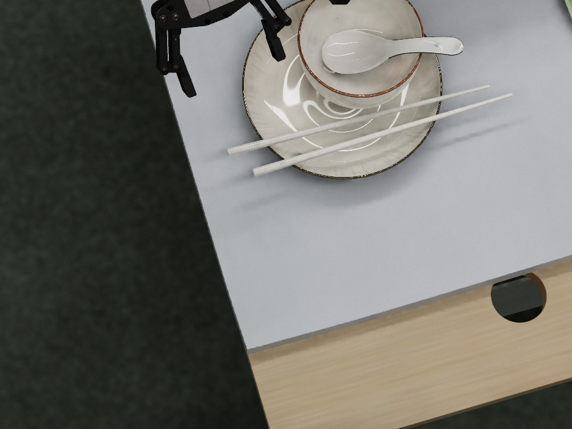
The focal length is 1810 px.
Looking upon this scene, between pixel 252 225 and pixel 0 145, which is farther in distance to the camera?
pixel 0 145

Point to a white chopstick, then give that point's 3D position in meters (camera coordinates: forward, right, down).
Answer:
(271, 166), at (1.598, -0.013, -0.042)

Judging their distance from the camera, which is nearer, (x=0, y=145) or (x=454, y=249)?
(x=454, y=249)

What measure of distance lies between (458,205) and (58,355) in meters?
0.757

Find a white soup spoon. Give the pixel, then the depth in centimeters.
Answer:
[341,51], 165.3 centimeters

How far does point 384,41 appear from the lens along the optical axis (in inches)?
64.07

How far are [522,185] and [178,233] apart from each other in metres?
0.727

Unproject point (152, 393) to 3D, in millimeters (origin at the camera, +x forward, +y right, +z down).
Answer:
(2213, -163, 219)

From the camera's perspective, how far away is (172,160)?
2302 millimetres

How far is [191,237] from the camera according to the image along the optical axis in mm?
2272

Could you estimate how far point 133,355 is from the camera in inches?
87.66

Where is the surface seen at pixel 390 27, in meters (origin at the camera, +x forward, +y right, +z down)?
(1.651, 0.095, -0.171)

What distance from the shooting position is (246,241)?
1620mm

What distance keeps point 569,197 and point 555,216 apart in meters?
0.022

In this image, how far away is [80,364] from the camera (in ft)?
7.289

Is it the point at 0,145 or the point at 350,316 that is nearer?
the point at 350,316

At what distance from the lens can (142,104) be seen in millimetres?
2323

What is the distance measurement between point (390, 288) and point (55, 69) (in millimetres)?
862

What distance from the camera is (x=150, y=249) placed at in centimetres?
226.7
